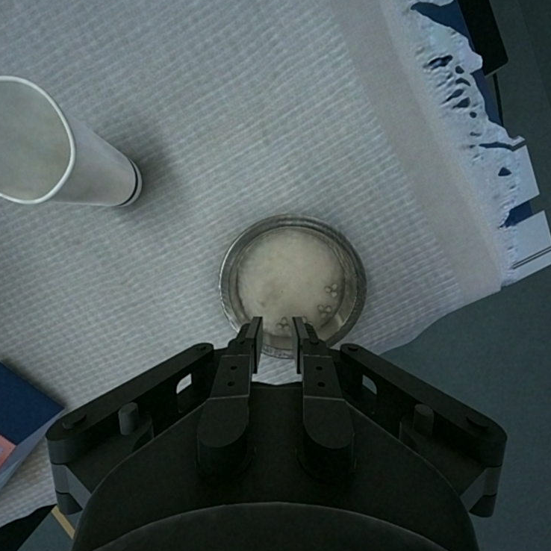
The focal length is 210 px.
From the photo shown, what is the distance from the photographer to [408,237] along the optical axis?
0.718 ft

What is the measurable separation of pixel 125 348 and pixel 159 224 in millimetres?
151

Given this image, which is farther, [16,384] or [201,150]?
[16,384]

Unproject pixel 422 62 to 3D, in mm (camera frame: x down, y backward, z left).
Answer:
(-204, -191, -139)

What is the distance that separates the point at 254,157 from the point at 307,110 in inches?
2.69

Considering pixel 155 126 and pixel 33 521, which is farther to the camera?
pixel 33 521

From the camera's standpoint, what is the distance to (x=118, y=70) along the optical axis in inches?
7.77

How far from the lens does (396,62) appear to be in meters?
0.19

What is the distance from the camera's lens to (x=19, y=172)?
0.517 ft

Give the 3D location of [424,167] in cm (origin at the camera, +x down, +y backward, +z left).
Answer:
(-11.1, -20.7, -15.1)

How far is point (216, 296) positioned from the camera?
0.23 m

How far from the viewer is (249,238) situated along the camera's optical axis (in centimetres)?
18.3

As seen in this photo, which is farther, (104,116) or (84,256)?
(84,256)

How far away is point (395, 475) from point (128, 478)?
0.06 m

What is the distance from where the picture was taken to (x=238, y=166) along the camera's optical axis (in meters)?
0.21

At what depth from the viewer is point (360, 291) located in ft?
0.62

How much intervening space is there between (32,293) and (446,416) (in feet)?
1.22
